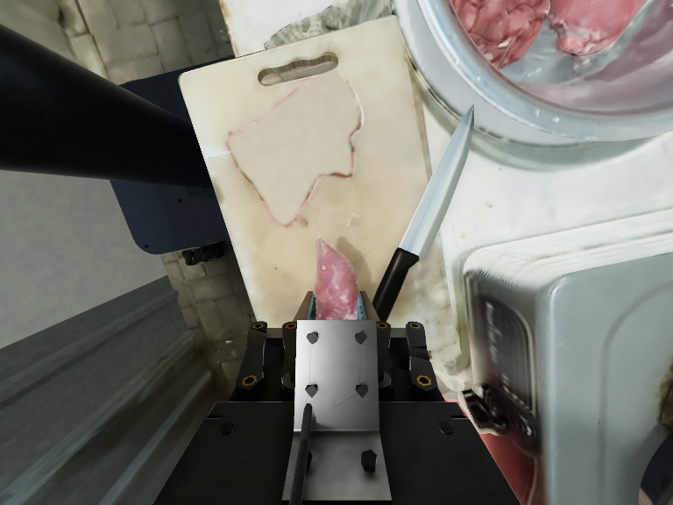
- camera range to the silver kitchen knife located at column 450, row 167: 238 mm
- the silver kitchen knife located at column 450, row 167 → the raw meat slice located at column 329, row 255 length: 156 mm
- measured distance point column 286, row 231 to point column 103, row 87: 350 mm
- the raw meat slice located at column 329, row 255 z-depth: 193 mm
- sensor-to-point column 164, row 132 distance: 430 mm
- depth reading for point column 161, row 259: 1037 mm
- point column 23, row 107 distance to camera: 239 mm
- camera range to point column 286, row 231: 252 mm
